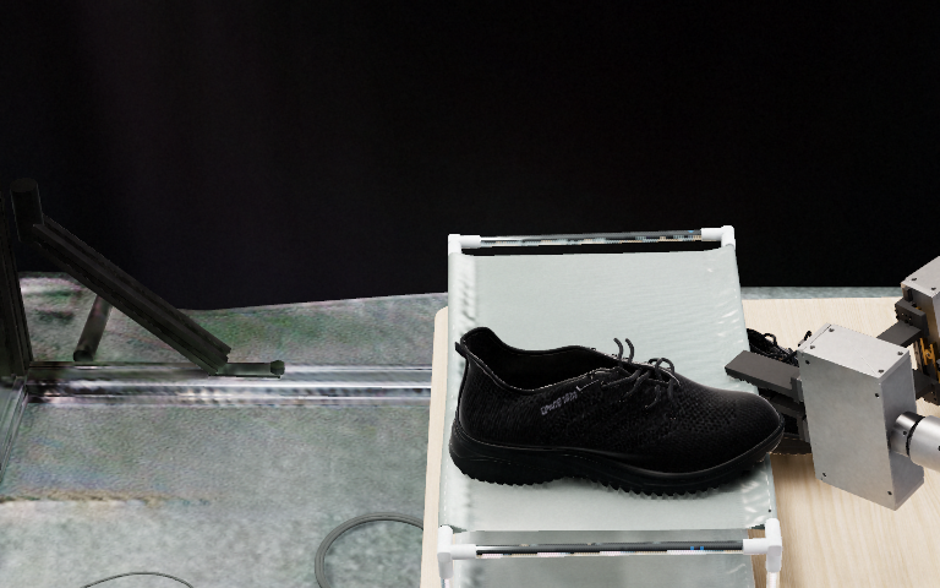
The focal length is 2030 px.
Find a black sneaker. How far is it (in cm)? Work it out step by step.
Pixel: (557, 391)
Opposite edges: (457, 402), (783, 430)
Size in pixels = √((783 - 457)² + (430 - 402)²) = 327 px
True size ≈ 26.7 cm
Depth = focal length × true size / size in pixels = 2030 × 26.7 / 327 = 165.8 cm
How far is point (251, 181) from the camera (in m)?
3.16
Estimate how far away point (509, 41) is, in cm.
306.4
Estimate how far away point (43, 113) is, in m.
3.19
